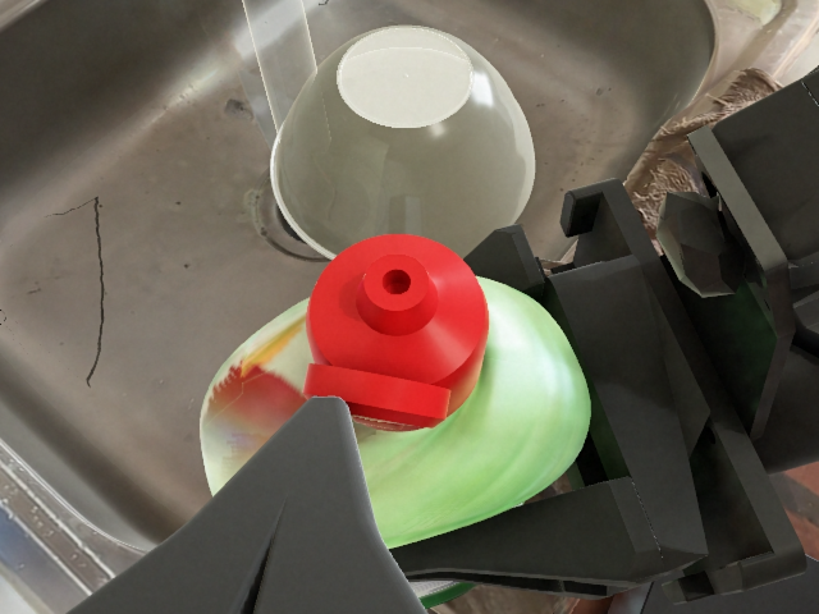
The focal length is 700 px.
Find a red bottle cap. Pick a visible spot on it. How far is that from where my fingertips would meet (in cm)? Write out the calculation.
Where the fingertips would meet: at (329, 434), depth ≈ 9.0 cm
Red bottle cap: at (380, 360), depth ≈ 9.8 cm
Ahead = object depth - fingertip depth = 9.8 - 9.0 = 0.8 cm
Right of the fingertips ≈ 0.6 cm
Down from the fingertips ≈ -0.9 cm
Straight-line distance = sqrt(ahead^2 + right^2 + down^2) = sqrt(0.8^2 + 0.6^2 + (-0.9)^2) = 1.3 cm
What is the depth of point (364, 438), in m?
0.115
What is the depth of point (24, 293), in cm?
54.0
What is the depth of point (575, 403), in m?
0.137
